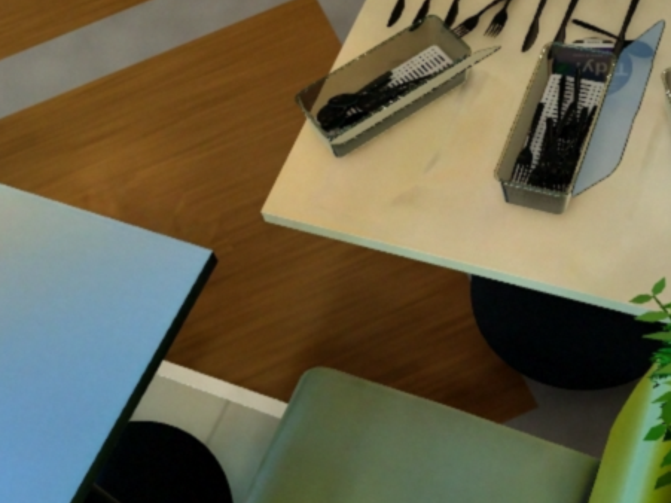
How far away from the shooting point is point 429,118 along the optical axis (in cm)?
145.1

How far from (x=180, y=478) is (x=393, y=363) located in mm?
509

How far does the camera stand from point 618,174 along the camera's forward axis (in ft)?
4.384

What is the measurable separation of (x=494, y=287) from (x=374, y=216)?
791mm

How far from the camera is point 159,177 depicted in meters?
2.455

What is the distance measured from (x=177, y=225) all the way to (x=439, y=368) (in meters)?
0.762

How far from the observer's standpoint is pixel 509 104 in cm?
143.6

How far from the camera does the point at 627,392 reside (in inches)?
76.03

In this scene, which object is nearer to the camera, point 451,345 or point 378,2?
point 378,2

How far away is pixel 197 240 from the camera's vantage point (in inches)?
91.83

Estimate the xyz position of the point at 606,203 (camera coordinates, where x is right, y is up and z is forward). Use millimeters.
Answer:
(379, 68, 1316)

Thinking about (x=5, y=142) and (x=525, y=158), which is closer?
(x=525, y=158)

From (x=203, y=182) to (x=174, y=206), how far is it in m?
0.093

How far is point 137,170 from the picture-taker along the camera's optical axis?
8.142ft

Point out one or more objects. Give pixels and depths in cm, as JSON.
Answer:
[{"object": "translucent cutlery tray", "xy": [429, 30], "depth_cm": 148.7}, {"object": "black fork", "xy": [567, 161], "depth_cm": 133.6}]

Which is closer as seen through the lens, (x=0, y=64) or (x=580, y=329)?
(x=580, y=329)

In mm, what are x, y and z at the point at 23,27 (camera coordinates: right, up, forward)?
(-912, 654, 2844)

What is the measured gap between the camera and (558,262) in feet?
4.207
